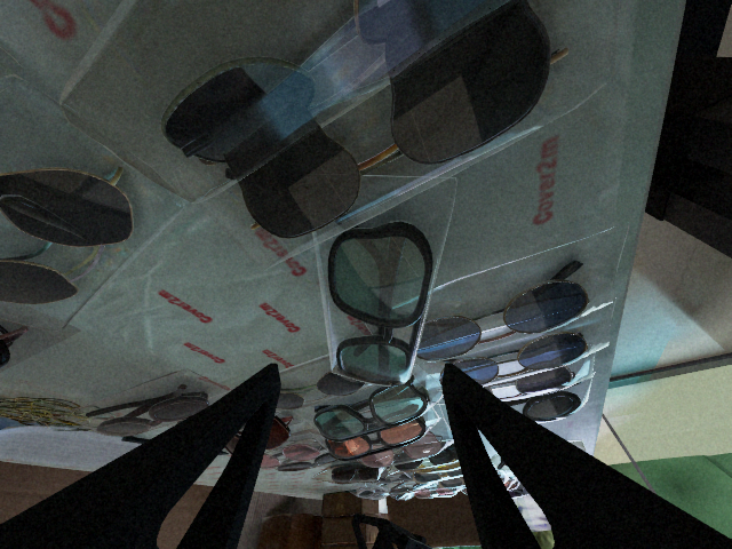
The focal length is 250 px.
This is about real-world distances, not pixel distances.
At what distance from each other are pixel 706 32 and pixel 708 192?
0.474 m

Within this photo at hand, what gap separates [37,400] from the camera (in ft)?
0.928

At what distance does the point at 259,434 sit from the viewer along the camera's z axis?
9.0 cm

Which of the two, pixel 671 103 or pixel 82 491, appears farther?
pixel 671 103

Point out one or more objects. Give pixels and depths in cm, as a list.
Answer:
- yellow rubber bands (42, 407): 29.4 cm
- oval sunglasses (151, 414): 26.0 cm

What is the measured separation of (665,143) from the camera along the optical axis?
283mm

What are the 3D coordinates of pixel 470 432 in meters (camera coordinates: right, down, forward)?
(0.038, 0.058, 0.090)

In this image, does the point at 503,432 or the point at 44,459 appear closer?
the point at 503,432

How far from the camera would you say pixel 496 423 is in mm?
67

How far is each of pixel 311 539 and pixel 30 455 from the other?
1.366m

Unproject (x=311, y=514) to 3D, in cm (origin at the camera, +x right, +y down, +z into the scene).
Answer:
(-29.3, 129.1, 133.2)

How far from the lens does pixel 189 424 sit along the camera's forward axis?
6.4 centimetres

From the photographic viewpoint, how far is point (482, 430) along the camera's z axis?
0.075 metres

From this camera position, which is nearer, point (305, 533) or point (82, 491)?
point (82, 491)

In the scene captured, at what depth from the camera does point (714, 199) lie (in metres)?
0.275

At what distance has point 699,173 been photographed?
298 mm

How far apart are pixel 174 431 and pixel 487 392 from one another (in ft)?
0.292

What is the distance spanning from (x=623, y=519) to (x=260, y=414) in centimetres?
10.0
